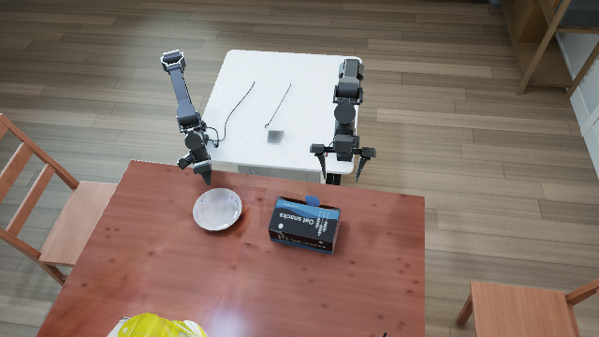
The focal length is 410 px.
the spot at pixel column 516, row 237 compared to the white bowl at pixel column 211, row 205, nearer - The white bowl at pixel column 211, row 205
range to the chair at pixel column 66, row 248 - 1.81 metres
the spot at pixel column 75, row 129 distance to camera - 2.85 metres
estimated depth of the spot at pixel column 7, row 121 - 1.68 metres
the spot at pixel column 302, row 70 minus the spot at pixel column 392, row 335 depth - 0.75 metres
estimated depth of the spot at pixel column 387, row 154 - 2.61 metres
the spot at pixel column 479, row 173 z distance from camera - 2.50 metres
